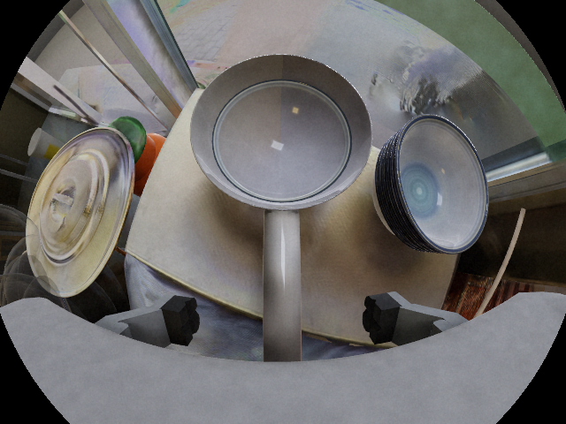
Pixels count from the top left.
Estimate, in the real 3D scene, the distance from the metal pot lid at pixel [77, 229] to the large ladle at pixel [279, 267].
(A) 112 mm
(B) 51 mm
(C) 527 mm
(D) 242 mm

(C)

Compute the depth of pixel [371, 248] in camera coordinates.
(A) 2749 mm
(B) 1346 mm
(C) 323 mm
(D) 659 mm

(C)

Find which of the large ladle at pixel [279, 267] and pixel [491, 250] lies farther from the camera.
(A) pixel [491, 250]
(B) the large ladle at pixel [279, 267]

(A)

